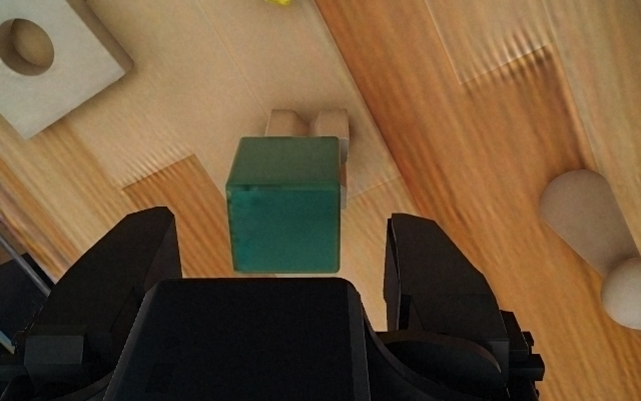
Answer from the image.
the green block located at <285, 220> physical width ... 3 cm
viewer distance to the green block located at <285, 220> ... 16 cm
